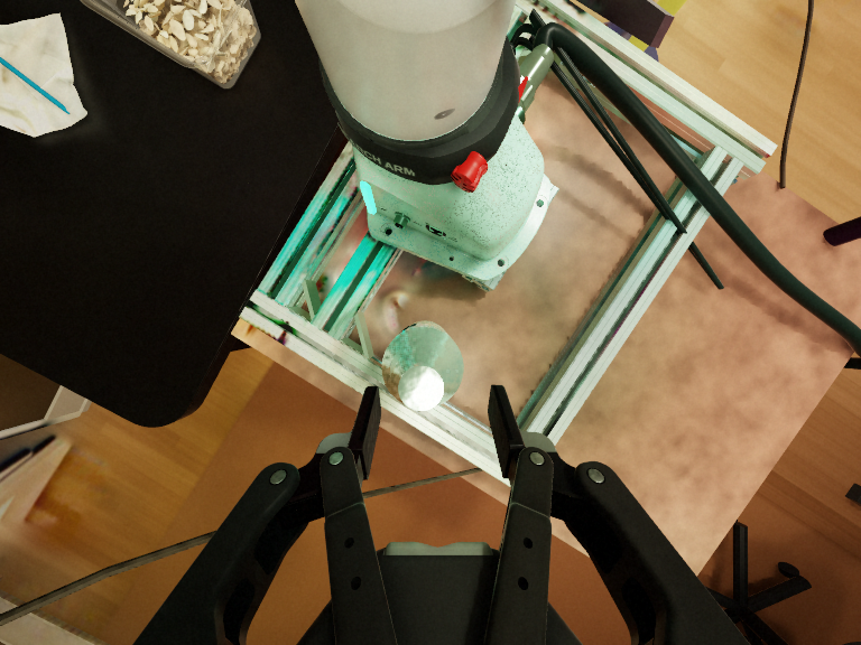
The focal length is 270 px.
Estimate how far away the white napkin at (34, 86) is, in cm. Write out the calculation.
Actual size ≈ 15.8 cm
Edge pixels: (17, 22), (47, 133)
Apparent size = √((47 − 17)² + (133 − 22)²) = 115 px
Depth = focal length × actual size / apparent size = 270 × 15.8 / 115 = 37.1 cm
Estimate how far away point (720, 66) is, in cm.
108.4
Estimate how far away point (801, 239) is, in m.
0.36
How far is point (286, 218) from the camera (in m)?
0.41
